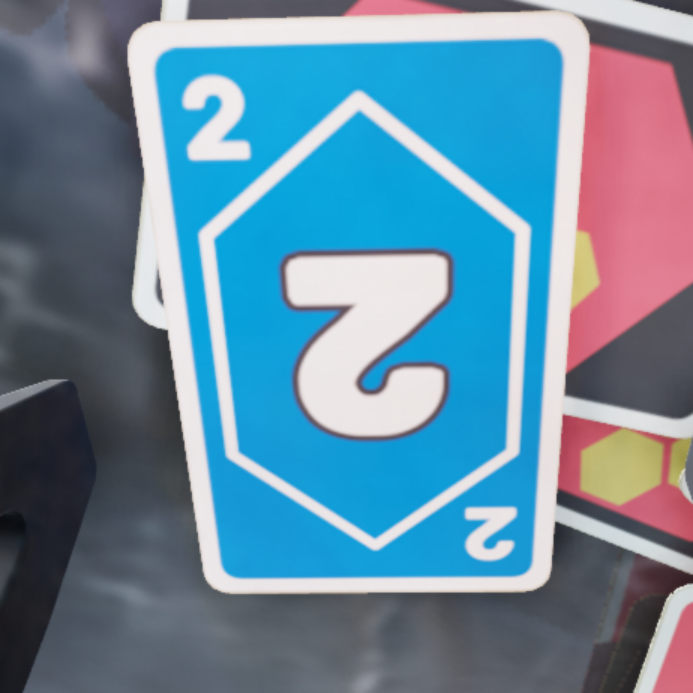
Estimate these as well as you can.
Vertically, in the tool's frame, how far is it from the tool tip's line to the spot at pixel <216, 579>, in cm? Roughly is fine. 4 centimetres down
Vertically, in the tool's frame, how far is it from the tool tip's line to the spot at pixel <443, 231>, in cm? Roughly is fine. 2 centimetres up
State the lateral offset of the spot at pixel <216, 579> with respect to the gripper tips. (Unit: cm) Roughly is fine. 3 centimetres left
Q: Based on the wrist camera image, which vertical direction must the end effector shift to point directly at the blue card located at <384, 180>? up
How far forward must the end effector still travel before its fingertips draw even with the blue card located at <384, 180>, in cm? Roughly is fine. 2 centimetres
Report the depth value at the spot at pixel <443, 231>. (Unit: cm) Roughly is fine. 9 centimetres
